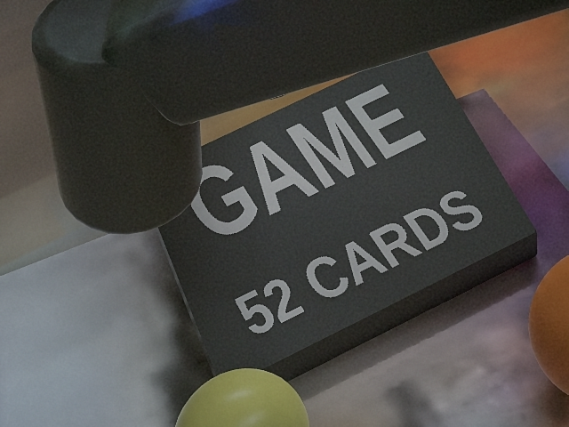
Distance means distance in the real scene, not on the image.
Give me the direct distance from the point at (215, 38) to the point at (110, 365).
203 mm
Estimate depth: the point at (194, 40).
517 mm
Say which is more distant from the camera: the point at (340, 276) or the point at (215, 38).
the point at (340, 276)
